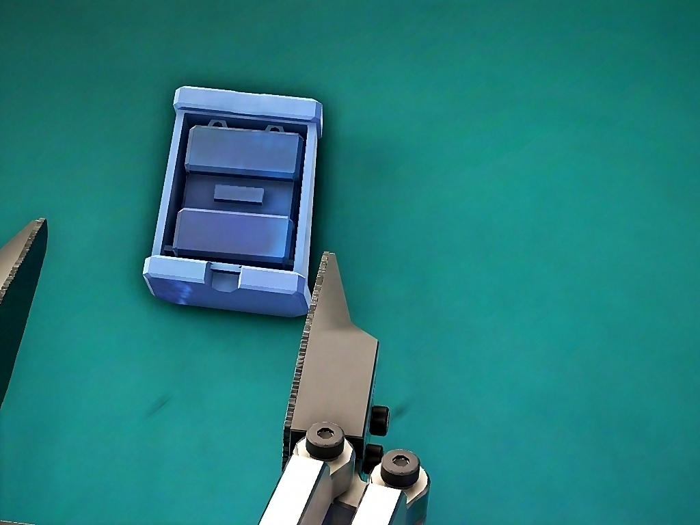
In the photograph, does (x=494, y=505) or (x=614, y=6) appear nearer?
(x=494, y=505)

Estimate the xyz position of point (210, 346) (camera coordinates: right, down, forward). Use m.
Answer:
(-0.029, 0.017, 0.463)

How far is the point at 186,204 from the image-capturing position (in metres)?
0.465

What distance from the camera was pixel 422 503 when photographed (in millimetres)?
354

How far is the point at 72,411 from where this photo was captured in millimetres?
458

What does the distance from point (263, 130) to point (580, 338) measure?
0.079m

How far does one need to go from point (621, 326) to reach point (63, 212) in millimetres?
120

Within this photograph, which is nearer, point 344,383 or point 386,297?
point 344,383

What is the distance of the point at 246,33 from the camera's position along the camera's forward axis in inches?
19.34

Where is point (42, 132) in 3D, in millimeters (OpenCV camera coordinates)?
(-66, -28, 483)

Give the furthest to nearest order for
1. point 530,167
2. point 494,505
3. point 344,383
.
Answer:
point 530,167 > point 494,505 > point 344,383

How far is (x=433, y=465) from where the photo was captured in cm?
45.2

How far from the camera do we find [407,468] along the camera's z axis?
35.2cm

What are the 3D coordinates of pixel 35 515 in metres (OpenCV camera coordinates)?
(-0.063, 0.051, 0.450)

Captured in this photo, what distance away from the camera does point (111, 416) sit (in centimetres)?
45.8

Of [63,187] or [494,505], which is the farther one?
[63,187]

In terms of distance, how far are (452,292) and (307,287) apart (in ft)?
0.101

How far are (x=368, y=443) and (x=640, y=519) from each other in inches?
3.61

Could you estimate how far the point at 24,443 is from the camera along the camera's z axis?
456mm

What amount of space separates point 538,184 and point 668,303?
3.8 centimetres

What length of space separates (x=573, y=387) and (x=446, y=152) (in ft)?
0.194

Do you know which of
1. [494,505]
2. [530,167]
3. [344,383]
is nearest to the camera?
[344,383]

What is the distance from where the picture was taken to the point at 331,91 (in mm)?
485
